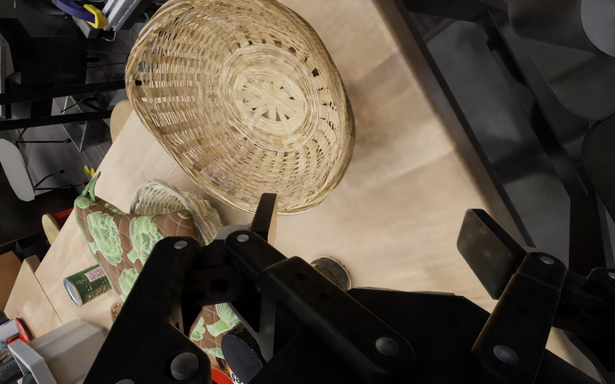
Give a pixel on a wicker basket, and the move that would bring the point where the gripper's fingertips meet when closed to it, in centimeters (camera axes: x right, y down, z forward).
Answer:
(259, 60), offset (-7.1, -12.1, 12.5)

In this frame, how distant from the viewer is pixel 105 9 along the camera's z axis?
22.27 inches

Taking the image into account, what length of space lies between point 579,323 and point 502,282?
0.079 feet

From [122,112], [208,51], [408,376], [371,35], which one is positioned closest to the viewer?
[408,376]

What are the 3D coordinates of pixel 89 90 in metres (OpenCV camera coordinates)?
(-1.033, -0.480, 1.613)

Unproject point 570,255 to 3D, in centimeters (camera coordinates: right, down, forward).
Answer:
(45.8, 11.1, 59.3)

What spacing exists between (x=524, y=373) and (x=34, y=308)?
1.932m

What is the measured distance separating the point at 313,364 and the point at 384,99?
21.5 centimetres

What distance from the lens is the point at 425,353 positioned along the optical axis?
0.077m

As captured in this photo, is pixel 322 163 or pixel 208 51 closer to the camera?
pixel 322 163

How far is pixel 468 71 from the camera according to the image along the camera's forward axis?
3.596ft

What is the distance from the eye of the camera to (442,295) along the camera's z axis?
0.096 meters

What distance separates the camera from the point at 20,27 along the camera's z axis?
1.474 meters

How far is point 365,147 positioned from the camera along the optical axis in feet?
0.898

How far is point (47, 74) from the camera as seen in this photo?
149.5 centimetres

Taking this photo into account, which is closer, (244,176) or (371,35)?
(371,35)

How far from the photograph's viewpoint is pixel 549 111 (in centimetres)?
100.7

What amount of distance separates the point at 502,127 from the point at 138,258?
1.113 metres
